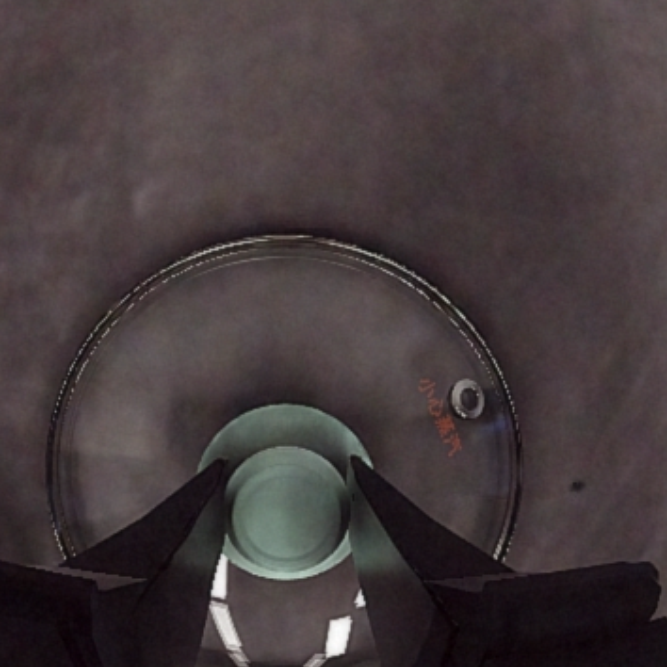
* **true distance pixel 345,174 to pixel 63,257:** 10.6 cm.
* **pixel 63,257 depth (from camera):** 15.9 cm.
* **which farther pixel 334,543 or pixel 485,251:** Pixel 485,251.
* **proximity winner pixel 560,19 vs pixel 34,321:** Pixel 34,321.
* **measured depth of pixel 345,174:** 17.3 cm.
* **direct distance pixel 534,247–pixel 485,251:** 2.1 cm.
